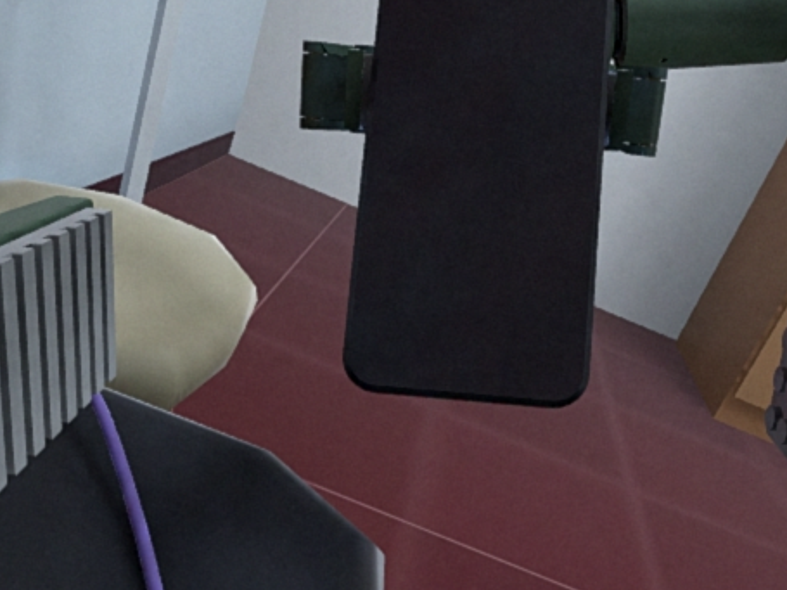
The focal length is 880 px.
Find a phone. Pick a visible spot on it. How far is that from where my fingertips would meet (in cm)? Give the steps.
Where the fingertips would meet: at (444, 296), depth: about 12.2 cm
Phone: at (490, 80), depth: about 25.8 cm
Ahead = object depth - fingertip depth = 25.8 - 12.2 = 13.6 cm
Right of the fingertips: about 1.8 cm
Down from the fingertips: about -6.8 cm
Straight-line distance = sqrt(ahead^2 + right^2 + down^2) = sqrt(13.6^2 + 1.8^2 + (-6.8)^2) = 15.3 cm
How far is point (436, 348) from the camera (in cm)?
24.7
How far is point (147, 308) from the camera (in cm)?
56.9
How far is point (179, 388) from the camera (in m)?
0.556
